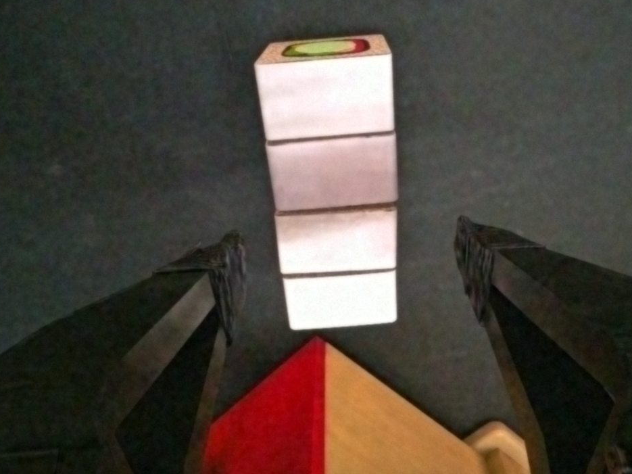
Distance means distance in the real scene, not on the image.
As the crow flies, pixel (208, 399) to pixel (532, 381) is 7.0 cm.
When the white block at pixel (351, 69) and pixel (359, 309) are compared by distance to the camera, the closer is the white block at pixel (351, 69).
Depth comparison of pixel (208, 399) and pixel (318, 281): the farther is pixel (318, 281).
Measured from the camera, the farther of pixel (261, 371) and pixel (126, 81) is pixel (261, 371).
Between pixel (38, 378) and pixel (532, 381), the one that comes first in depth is pixel (38, 378).
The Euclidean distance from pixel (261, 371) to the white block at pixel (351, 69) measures 15.0 cm.
